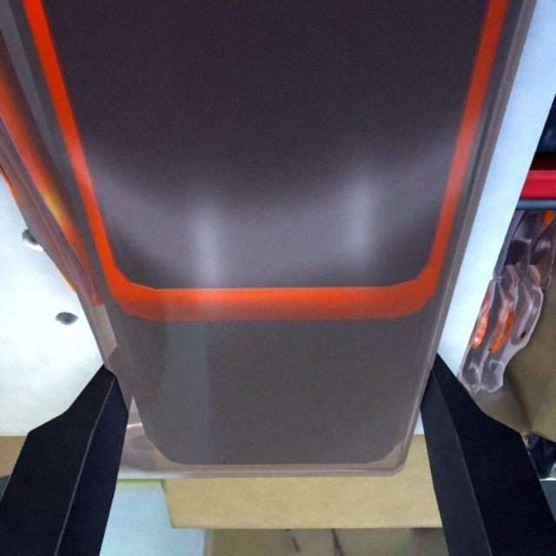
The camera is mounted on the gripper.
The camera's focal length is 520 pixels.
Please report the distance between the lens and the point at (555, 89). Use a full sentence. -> The camera is separated from the point at (555, 89) by 91 millimetres.
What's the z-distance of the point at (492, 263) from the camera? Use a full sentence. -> The point at (492, 263) appears at a camera distance of 117 millimetres.
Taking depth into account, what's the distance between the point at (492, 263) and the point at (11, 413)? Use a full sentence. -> The distance separating the point at (492, 263) and the point at (11, 413) is roughly 138 millimetres.
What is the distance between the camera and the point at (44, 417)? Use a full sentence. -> From where the picture was taken, the point at (44, 417) is about 156 millimetres away.
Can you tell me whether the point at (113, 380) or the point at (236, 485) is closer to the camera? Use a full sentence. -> From the camera's viewpoint, the closer of the point at (113, 380) and the point at (236, 485) is the point at (113, 380).
